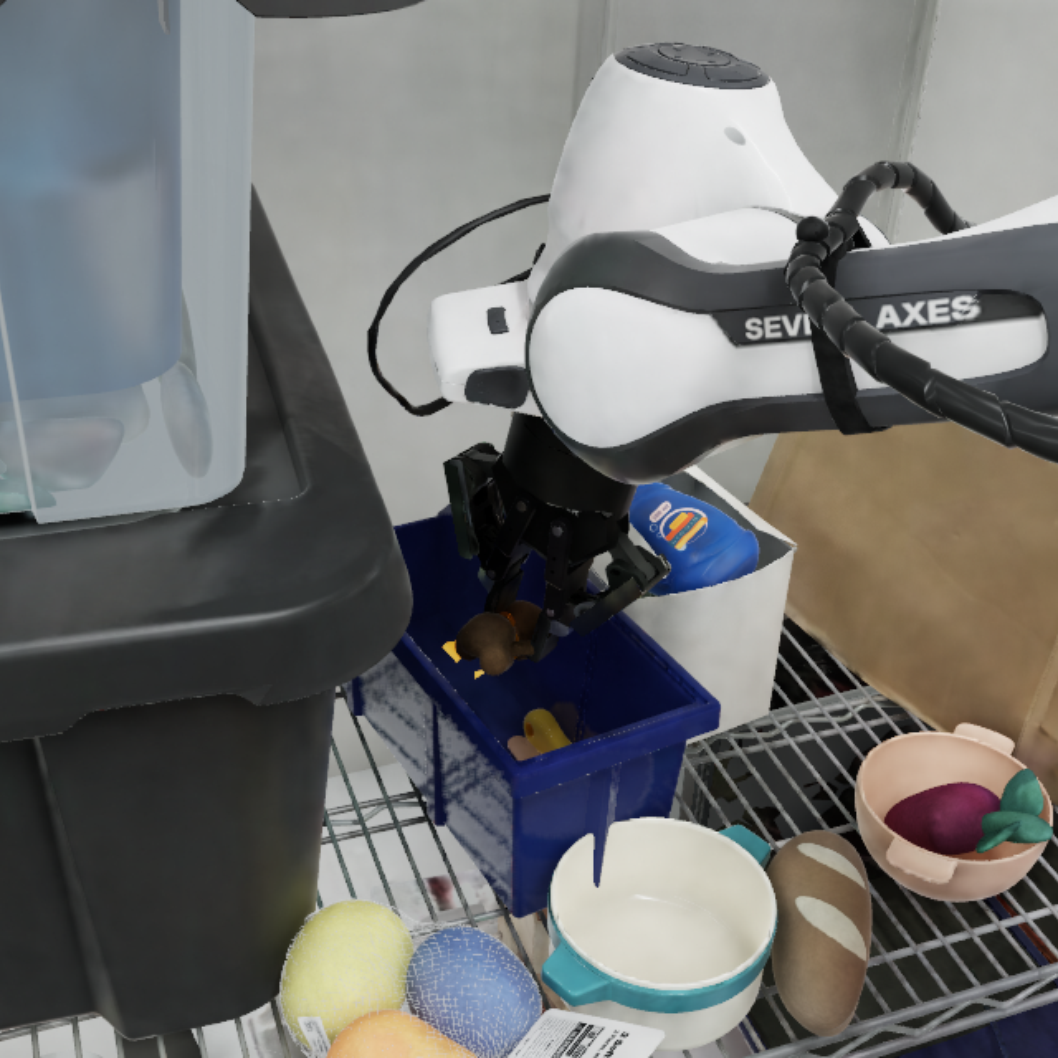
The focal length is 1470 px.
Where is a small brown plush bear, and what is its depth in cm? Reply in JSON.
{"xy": [473, 643], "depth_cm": 82.6}
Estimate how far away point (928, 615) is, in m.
1.030
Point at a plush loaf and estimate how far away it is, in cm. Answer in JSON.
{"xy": [809, 939], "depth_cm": 78.5}
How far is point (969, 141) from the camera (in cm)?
176.3
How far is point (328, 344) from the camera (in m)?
1.691
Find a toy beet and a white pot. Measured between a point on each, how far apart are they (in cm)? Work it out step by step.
Toy beet: at (926, 817), depth ≈ 89.7 cm
White pot: at (667, 951), depth ≈ 84.1 cm
Offset across the image ≈ 17.4 cm
Depth offset = 89.7 - 84.1 = 5.6 cm
Distance = sqrt(offset across the image^2 + depth offset^2) = sqrt(17.4^2 + 5.6^2) = 18.3 cm
